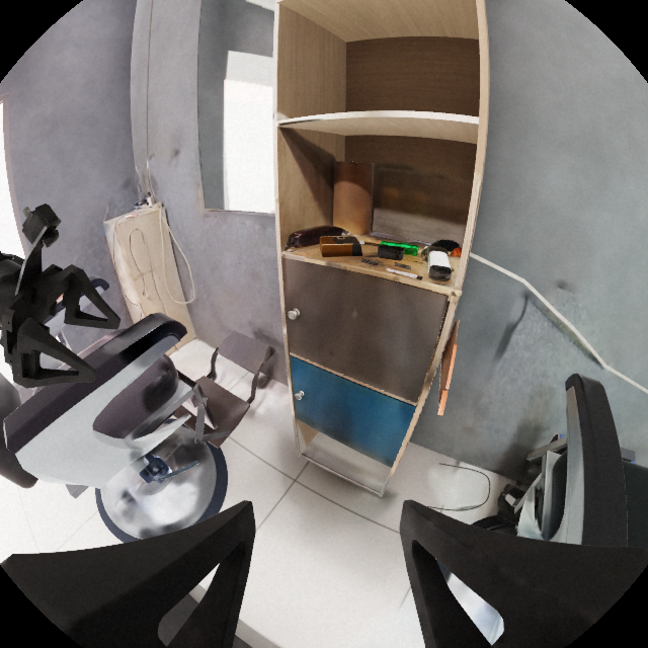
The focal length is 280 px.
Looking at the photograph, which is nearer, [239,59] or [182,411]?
[239,59]

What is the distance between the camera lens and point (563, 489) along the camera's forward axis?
378mm

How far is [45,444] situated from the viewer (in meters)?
0.300

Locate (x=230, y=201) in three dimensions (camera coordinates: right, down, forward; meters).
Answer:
(-0.362, -0.471, 0.963)

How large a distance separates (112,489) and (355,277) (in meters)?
1.267

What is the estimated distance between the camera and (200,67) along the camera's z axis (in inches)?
27.43

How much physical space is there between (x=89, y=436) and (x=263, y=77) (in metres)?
1.090

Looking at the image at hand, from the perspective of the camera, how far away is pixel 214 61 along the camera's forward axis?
0.658 metres

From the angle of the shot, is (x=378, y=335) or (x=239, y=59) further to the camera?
(x=239, y=59)

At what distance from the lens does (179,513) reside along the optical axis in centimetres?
79.0

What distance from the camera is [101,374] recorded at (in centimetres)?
41.4

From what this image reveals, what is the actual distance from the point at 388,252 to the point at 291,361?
16.25 inches

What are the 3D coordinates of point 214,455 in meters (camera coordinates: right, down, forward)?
(-0.486, 0.580, 1.073)

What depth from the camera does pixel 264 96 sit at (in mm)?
660

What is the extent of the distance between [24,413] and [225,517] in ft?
1.923

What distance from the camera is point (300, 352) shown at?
2.454ft

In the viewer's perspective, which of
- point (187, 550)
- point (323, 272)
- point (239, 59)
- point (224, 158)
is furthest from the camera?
point (224, 158)
